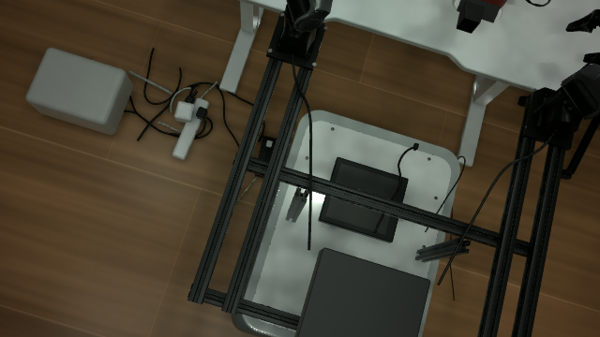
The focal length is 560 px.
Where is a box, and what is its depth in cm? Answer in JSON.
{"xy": [76, 96], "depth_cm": 197.8}
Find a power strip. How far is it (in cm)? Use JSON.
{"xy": [192, 129], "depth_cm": 212.0}
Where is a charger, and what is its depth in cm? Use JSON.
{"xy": [186, 116], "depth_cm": 209.6}
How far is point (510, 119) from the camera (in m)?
2.267
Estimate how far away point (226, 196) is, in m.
1.192
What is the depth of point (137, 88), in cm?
216.9
